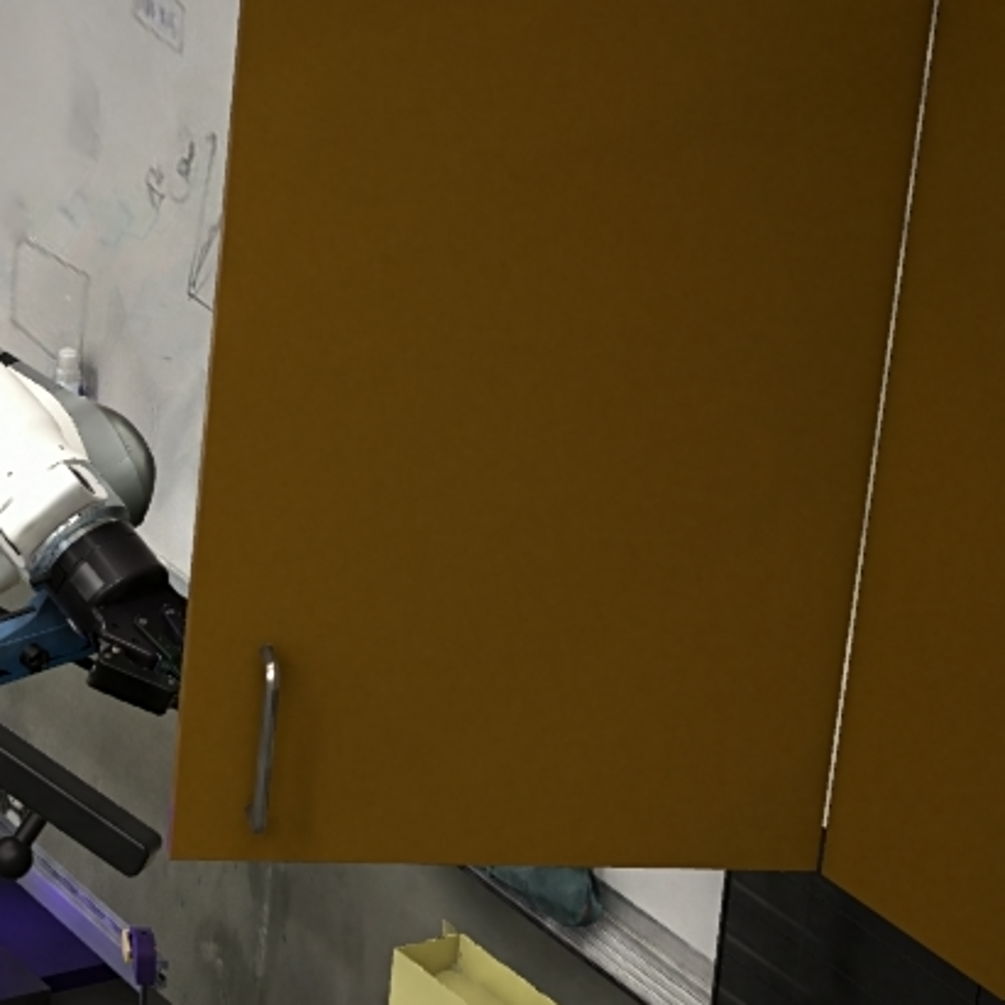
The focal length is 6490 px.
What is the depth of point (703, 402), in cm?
432.8
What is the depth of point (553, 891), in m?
5.54
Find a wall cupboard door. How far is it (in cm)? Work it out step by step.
Pixel: (531, 514)
Edge pixels: (205, 400), (872, 458)
Span in pixels = √((872 − 205)² + (458 − 400)²) = 670 px
True span ≈ 45.5 cm
Depth = focal length × true span ÷ span in pixels = 6490 × 45.5 ÷ 670 = 440.7 cm
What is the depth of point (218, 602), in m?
4.36
